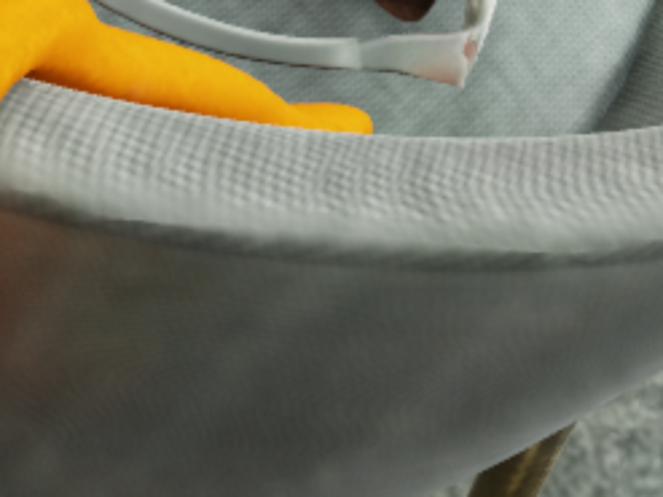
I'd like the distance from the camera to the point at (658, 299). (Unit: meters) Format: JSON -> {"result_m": 0.505}
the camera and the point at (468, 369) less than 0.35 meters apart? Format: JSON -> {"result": false}
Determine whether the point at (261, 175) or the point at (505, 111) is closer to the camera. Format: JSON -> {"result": "point at (261, 175)"}
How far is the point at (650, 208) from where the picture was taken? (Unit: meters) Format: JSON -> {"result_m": 0.449}
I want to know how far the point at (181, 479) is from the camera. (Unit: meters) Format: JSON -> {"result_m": 0.636}
